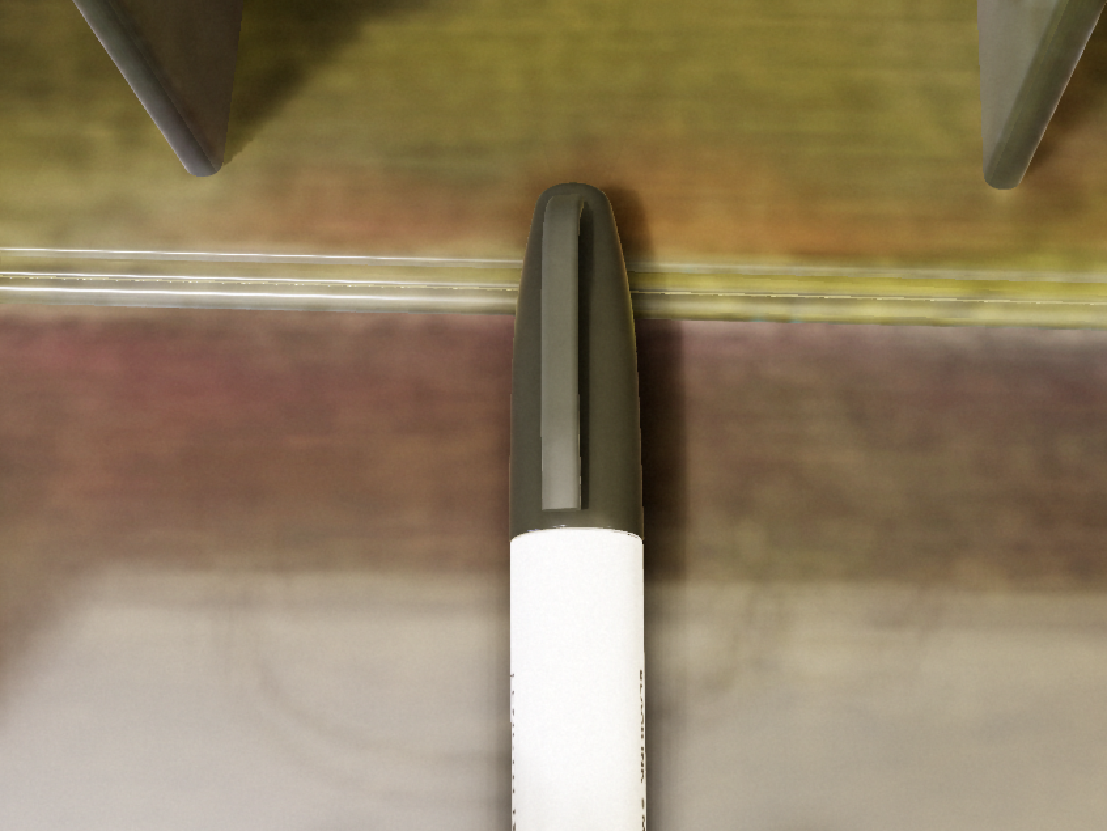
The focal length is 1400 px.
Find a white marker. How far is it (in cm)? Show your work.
Pixel: (580, 592)
Edge pixels: (511, 767), (644, 766)
Size in the image = √((644 − 511)² + (767 − 766)²) = 133 px
True size ≈ 1.7 cm
Distance = focal length × true size / size in the image = 1400 × 1.7 / 133 = 17.9 cm
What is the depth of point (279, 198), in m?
0.214
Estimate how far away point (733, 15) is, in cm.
22.2
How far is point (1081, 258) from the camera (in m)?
0.210
